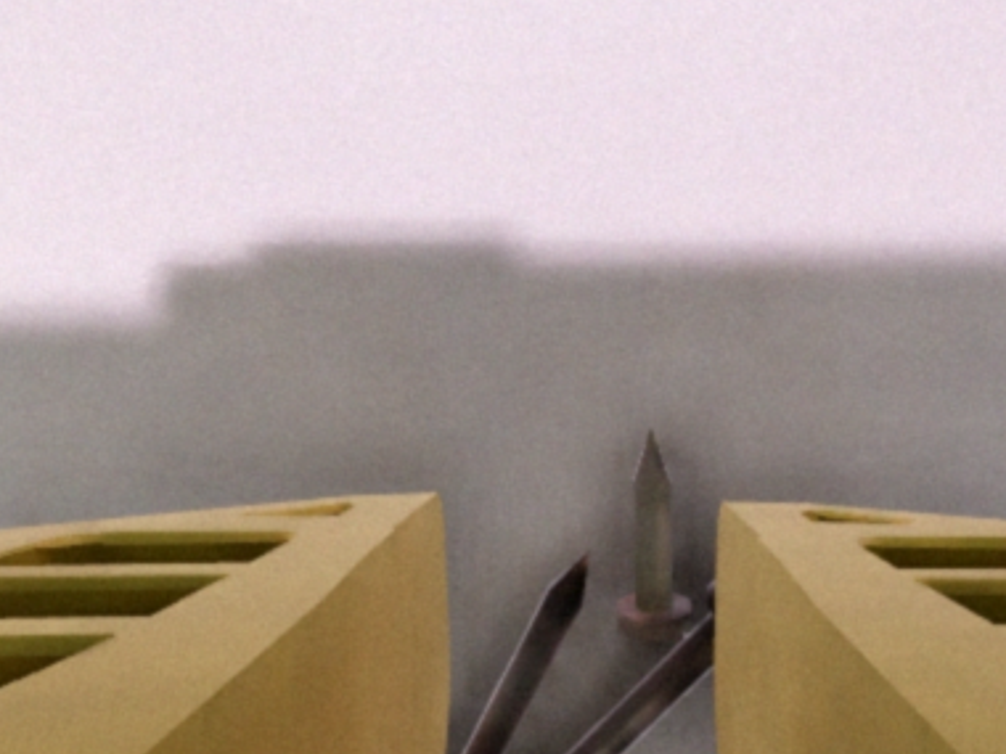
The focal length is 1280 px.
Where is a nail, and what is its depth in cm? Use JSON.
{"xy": [647, 612], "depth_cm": 9.5}
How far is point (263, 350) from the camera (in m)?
0.10
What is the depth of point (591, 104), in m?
0.09
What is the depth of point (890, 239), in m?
0.09
